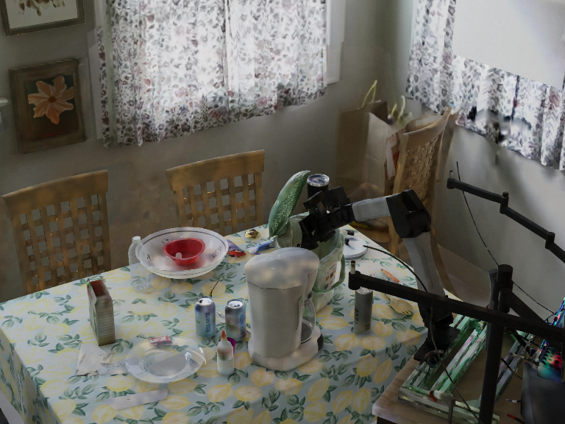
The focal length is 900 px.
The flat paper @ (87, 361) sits 9.0 feet from the camera.
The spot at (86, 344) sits 9.2 feet from the camera.
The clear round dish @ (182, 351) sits 9.1 feet from the camera.
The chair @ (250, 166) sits 12.0 feet from the camera.
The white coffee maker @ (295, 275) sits 8.5 feet from the camera.
